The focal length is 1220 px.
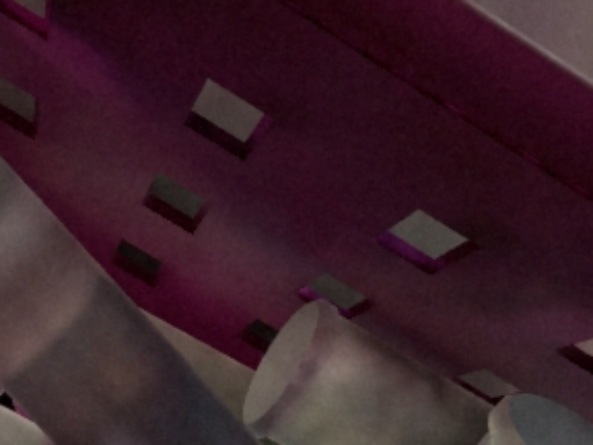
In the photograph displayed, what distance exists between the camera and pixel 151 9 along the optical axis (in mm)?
94

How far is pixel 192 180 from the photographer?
0.385 ft

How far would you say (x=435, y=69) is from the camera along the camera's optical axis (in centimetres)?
8.8

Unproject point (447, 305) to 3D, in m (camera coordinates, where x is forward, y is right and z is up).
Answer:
(0.118, 0.014, -0.008)

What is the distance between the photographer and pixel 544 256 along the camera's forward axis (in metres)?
0.10

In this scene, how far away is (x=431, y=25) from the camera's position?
0.09m

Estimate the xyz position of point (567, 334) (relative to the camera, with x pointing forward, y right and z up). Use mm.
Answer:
(113, 24, -10)

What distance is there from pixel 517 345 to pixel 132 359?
0.04 metres

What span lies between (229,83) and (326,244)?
0.079ft

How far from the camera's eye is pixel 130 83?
106mm

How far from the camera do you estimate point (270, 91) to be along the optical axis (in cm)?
9.7

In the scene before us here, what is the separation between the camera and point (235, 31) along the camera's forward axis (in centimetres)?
9.2

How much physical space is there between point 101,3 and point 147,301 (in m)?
0.06

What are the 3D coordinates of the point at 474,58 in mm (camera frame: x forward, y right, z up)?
(89, 12, 12)

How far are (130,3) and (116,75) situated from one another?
1.2 cm

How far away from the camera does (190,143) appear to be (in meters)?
0.11
